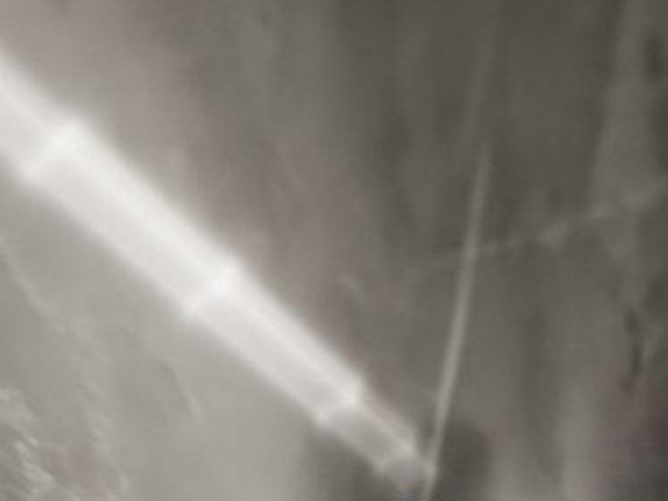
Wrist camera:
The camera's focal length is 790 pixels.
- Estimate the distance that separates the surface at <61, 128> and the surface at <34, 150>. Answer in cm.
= 0.4
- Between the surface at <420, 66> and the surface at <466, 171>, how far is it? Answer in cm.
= 1.0
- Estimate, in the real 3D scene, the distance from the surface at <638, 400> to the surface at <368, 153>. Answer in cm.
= 4.0
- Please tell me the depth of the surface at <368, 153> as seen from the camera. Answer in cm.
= 6.9
